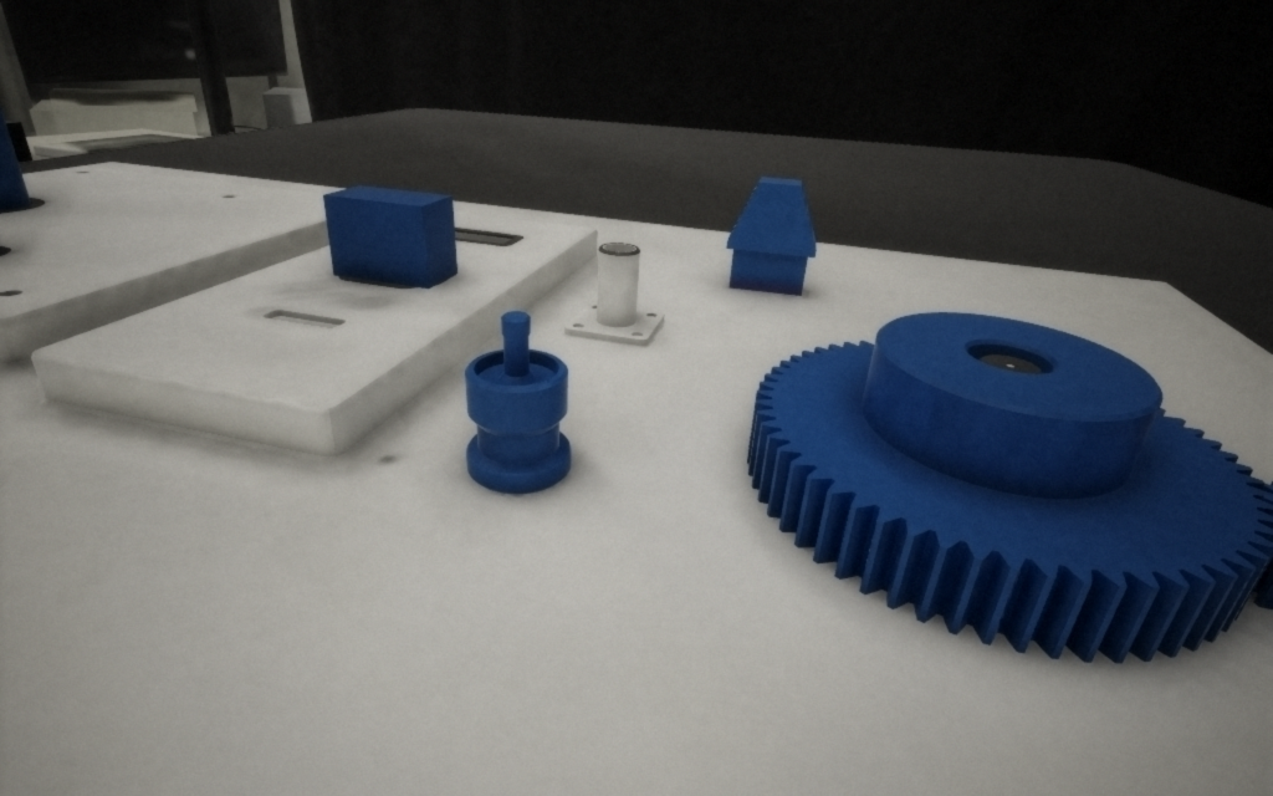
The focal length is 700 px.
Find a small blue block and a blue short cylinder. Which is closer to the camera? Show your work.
Small blue block: pixel (768, 233), depth ≈ 16.9 cm
Blue short cylinder: pixel (522, 383), depth ≈ 9.0 cm
Compare the depths: 9.0 < 16.9
Answer: blue short cylinder
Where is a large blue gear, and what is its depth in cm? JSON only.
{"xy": [1041, 483], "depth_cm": 7.9}
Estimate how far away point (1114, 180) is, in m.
0.457
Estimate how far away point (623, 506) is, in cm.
9.1
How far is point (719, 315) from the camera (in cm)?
15.9
